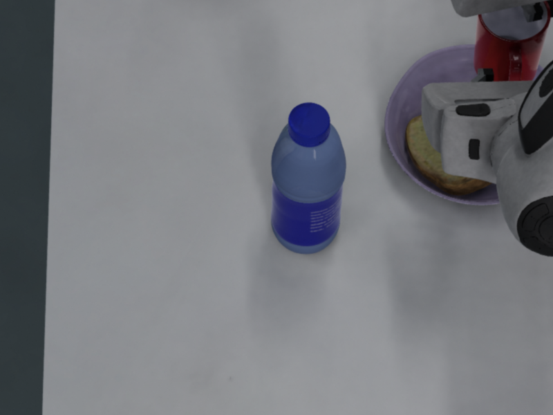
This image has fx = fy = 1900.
Prompt: Could you estimate how far the blue drink bottle located at (314, 220) is from the camera, in cm?
Response: 191 centimeters

Prompt: Looking at this photo, what's the depth of the point at (181, 366), in cm?
Response: 191 centimeters

Prompt: Is it the point at (60, 69) or the point at (500, 160) that's closer to the camera?
Response: The point at (500, 160)

